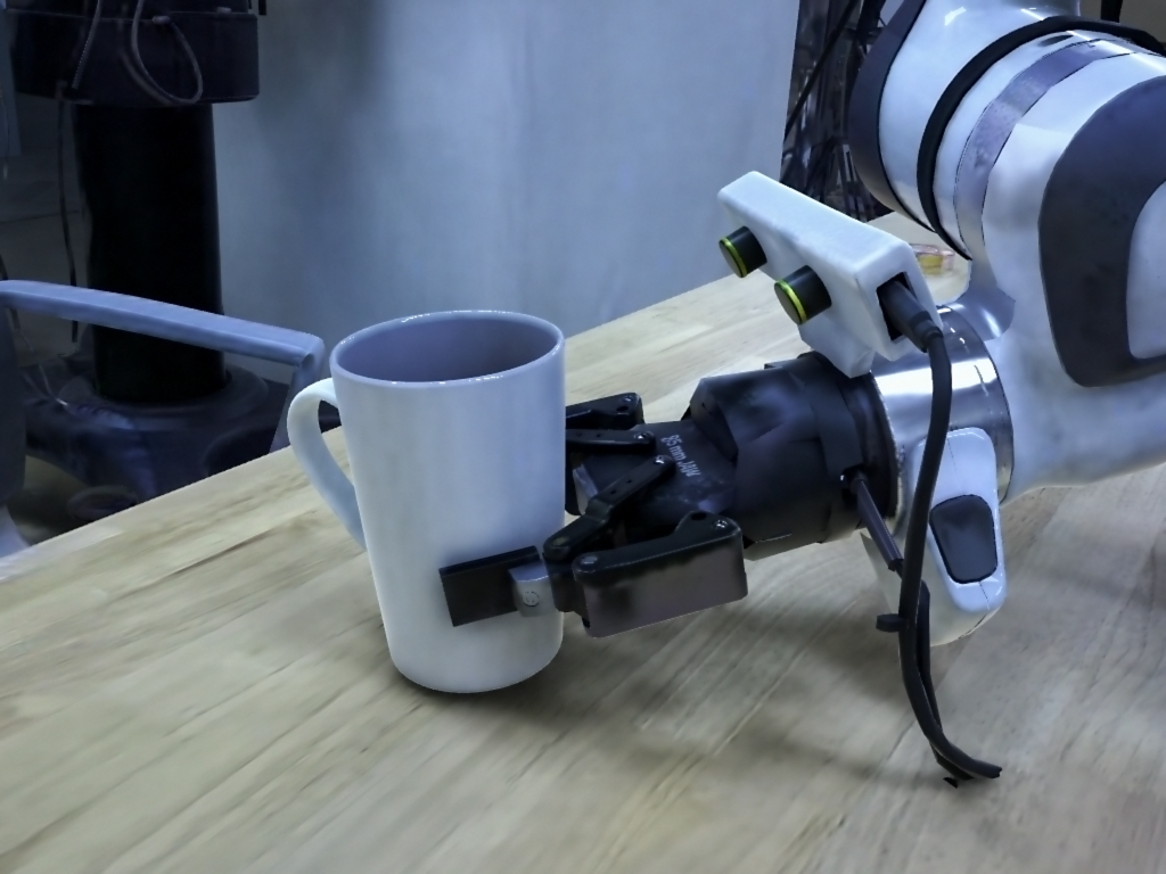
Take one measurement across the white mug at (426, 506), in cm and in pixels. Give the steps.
Real span ≈ 14.3 cm
Opposite edges: (426, 314), (426, 687)
Apparent span = 687 - 314 = 373 px
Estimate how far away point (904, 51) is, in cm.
48.0
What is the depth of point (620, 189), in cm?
218.6
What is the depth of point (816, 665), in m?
0.474
